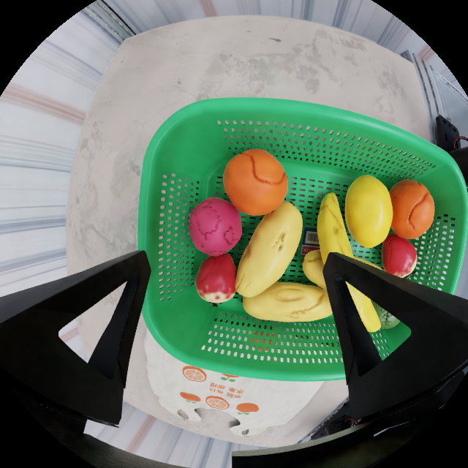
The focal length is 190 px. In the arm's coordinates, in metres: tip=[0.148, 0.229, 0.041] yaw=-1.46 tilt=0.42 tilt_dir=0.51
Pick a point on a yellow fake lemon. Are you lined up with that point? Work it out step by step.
Yellow fake lemon: at (372, 202)
Going straight down, the gripper lands at: (255, 234)
Error right in the picture ~ 0.125 m
Error up in the picture ~ 0.039 m
Picture right, in the arm's axes = (cos(yaw), sin(yaw)) = (cos(-1.46), sin(-1.46)) = (0.111, -0.994)
Picture up, in the arm's axes = (-sin(yaw), cos(yaw)) = (0.994, 0.111)
Move = error right * picture right + error up * picture up = 0.125 * (0.111, -0.994) + 0.039 * (0.994, 0.111) = (0.053, -0.120) m
Target = tip + move = (0.148, 0.229) + (0.053, -0.120) = (0.201, 0.109) m
Distance to move = sqrt(0.053**2 + (-0.120)**2) = 0.131 m
Lined up (within 0.02 m)? 0.131 >= 0.02, so no
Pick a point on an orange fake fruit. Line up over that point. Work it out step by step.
Orange fake fruit: at (247, 184)
Going straight down, the gripper lands at: (255, 234)
Error right in the picture ~ -0.006 m
Error up in the picture ~ 0.050 m
Picture right, in the arm's axes = (cos(yaw), sin(yaw)) = (cos(-1.46), sin(-1.46)) = (0.111, -0.994)
Picture up, in the arm's axes = (-sin(yaw), cos(yaw)) = (0.994, 0.111)
Move = error right * picture right + error up * picture up = -0.006 * (0.111, -0.994) + 0.050 * (0.994, 0.111) = (0.049, 0.012) m
Target = tip + move = (0.148, 0.229) + (0.049, 0.012) = (0.197, 0.241) m
Distance to move = sqrt(0.049**2 + 0.012**2) = 0.050 m
Lined up before moving (within 0.02 m)? 0.050 >= 0.02, so no
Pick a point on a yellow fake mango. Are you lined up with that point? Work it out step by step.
Yellow fake mango: at (256, 263)
Going straight down, the gripper lands at: (255, 234)
Error right in the picture ~ 0.003 m
Error up in the picture ~ -0.028 m
Picture right, in the arm's axes = (cos(yaw), sin(yaw)) = (cos(-1.46), sin(-1.46)) = (0.111, -0.994)
Picture up, in the arm's axes = (-sin(yaw), cos(yaw)) = (0.994, 0.111)
Move = error right * picture right + error up * picture up = 0.003 * (0.111, -0.994) + (-0.028) * (0.994, 0.111) = (-0.027, -0.006) m
Target = tip + move = (0.148, 0.229) + (-0.027, -0.006) = (0.121, 0.223) m
Distance to move = sqrt((-0.027)**2 + (-0.006)**2) = 0.028 m
Lined up (within 0.02 m)? 0.028 >= 0.02, so no
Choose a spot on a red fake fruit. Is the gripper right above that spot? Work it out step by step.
Red fake fruit: at (217, 285)
Going straight down, the gripper lands at: (255, 234)
Error right in the picture ~ -0.038 m
Error up in the picture ~ -0.055 m
Picture right, in the arm's axes = (cos(yaw), sin(yaw)) = (cos(-1.46), sin(-1.46)) = (0.111, -0.994)
Picture up, in the arm's axes = (-sin(yaw), cos(yaw)) = (0.994, 0.111)
Move = error right * picture right + error up * picture up = -0.038 * (0.111, -0.994) + (-0.055) * (0.994, 0.111) = (-0.059, 0.032) m
Target = tip + move = (0.148, 0.229) + (-0.059, 0.032) = (0.089, 0.261) m
Distance to move = sqrt((-0.059)**2 + 0.032**2) = 0.067 m
Lined up (within 0.02 m)? 0.067 >= 0.02, so no
